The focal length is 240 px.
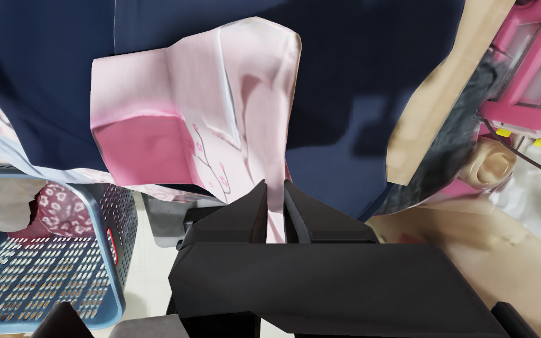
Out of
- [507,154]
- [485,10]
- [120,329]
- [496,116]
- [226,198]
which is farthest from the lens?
[507,154]

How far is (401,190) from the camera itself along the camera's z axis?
0.444m

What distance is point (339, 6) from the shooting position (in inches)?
10.56

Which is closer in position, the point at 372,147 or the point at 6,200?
the point at 372,147

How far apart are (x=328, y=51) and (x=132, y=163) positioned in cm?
28.3

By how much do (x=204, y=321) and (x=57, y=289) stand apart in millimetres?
846

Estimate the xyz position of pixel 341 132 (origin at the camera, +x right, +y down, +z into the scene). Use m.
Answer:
(0.099, -0.050, 0.339)

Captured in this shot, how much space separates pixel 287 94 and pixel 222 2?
19.8 centimetres

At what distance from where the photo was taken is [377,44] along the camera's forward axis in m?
0.292

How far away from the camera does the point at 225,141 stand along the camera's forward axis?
0.219 metres

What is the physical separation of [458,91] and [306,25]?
0.245 metres

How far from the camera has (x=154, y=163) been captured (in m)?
0.316

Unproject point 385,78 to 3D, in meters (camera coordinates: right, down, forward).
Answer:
(0.148, -0.116, 0.313)

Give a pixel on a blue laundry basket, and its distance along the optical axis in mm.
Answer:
[114, 304], 623 mm

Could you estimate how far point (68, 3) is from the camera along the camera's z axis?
0.854 ft

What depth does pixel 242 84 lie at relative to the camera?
0.498 feet

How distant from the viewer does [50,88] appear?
0.942ft

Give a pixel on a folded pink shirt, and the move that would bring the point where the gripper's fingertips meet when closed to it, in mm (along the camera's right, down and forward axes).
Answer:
(228,95), offset (-34, -66, 38)
